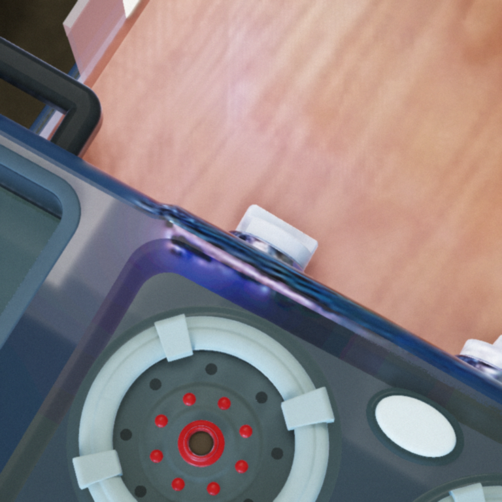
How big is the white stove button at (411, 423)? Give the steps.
Actual size ≈ 2.9 cm
Edge pixels: (377, 404), (454, 447)
Size in pixels = √((454 - 377)² + (447 - 404)²) = 88 px
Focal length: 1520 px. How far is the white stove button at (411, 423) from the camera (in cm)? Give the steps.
Distance = focal length · actual size / size in pixels = 1520 · 2.9 / 88 = 50.1 cm
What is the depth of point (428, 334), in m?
0.56
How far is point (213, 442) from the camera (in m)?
0.51
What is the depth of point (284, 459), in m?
0.51
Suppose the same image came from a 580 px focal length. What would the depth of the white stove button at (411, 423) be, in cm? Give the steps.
Distance = focal length · actual size / size in pixels = 580 · 2.9 / 88 = 19.1 cm
